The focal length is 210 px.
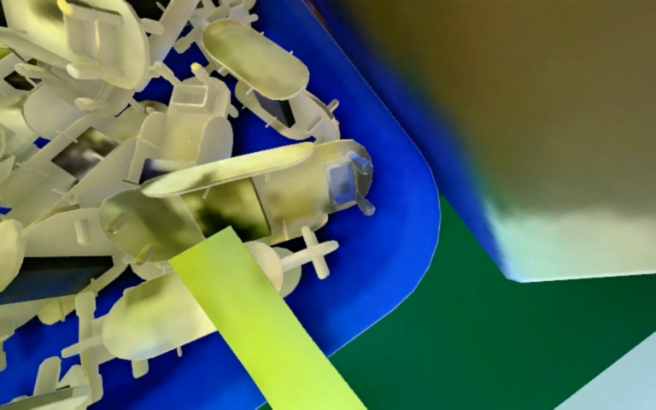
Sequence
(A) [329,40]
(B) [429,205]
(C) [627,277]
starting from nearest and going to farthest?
(B) [429,205], (A) [329,40], (C) [627,277]

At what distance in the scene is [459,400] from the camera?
2.144 feet

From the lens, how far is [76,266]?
0.246 ft

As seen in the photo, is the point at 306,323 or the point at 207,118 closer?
the point at 306,323

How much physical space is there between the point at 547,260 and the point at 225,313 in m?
0.099

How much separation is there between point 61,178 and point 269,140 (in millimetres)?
91

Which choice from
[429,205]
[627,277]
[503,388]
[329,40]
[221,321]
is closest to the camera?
[221,321]

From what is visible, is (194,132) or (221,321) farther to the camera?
(194,132)

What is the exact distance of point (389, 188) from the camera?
3.50 inches

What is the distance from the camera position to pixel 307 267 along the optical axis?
0.303 feet

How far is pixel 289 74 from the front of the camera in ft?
0.269

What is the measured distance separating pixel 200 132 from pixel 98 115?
47 millimetres

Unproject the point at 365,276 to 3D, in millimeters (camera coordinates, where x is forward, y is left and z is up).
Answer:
(78, -14, -26)

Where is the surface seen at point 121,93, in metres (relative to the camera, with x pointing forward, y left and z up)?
(0.095, 0.091, 0.049)

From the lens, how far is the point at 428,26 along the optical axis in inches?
2.65

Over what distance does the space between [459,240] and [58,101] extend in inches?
36.44

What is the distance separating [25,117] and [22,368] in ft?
0.335

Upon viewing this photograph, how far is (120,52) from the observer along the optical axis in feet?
0.237

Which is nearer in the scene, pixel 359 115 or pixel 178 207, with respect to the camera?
pixel 178 207

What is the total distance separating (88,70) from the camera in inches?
2.56

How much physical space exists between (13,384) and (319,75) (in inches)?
7.26

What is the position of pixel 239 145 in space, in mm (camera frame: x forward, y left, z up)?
(111, 46, 31)

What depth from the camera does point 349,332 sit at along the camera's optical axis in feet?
0.232
